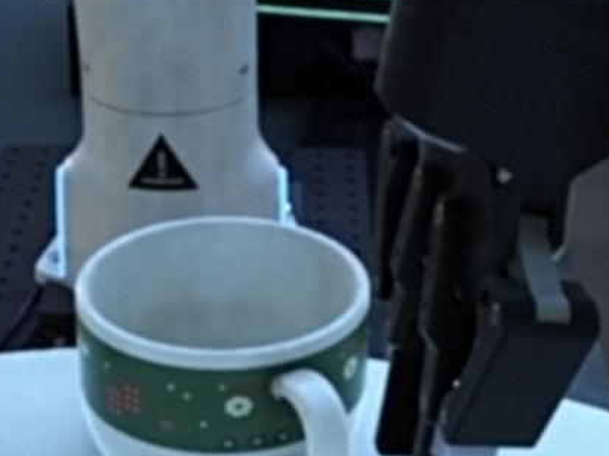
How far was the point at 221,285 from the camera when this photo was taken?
713 mm

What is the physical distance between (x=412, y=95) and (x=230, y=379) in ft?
0.653

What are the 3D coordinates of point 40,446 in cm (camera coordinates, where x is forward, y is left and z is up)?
(68.8, 11.4, -9.4)

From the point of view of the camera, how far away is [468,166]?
0.453 meters

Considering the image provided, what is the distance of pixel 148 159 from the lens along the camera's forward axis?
98.4 centimetres

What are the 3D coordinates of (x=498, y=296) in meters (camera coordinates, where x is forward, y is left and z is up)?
(0.416, -0.050, -0.018)

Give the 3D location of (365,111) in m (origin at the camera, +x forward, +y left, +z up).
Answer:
(1.474, -0.055, 0.106)

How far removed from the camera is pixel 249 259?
0.707 metres

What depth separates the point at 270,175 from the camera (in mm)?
1031

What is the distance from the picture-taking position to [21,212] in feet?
4.127

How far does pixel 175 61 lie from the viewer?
3.140 feet

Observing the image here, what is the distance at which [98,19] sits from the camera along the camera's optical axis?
95.9 centimetres

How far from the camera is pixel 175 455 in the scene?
0.619m
